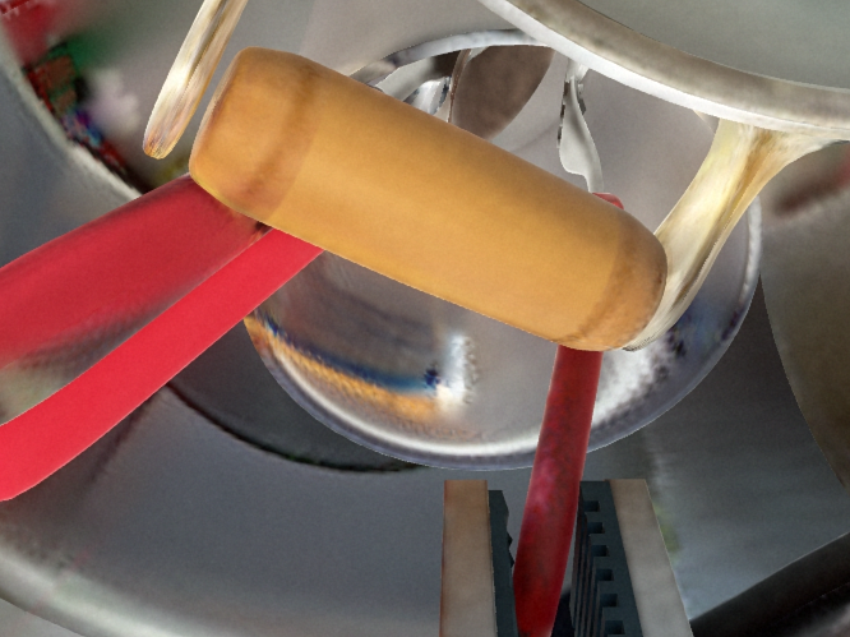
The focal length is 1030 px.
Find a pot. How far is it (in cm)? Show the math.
Position in the image: (581, 273)
Opposite edges: (189, 162), (723, 244)
Size in pixels = √((723 - 189)² + (244 - 162)²) = 540 px
Real size ≈ 7.8 cm
Distance = focal length × real size / size in pixels = 1030 × 7.8 / 540 = 14.9 cm
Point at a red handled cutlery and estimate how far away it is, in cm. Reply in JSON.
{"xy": [105, 273], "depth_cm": 13.3}
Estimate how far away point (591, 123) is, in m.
0.262
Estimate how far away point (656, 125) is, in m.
0.221
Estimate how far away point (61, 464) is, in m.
0.139
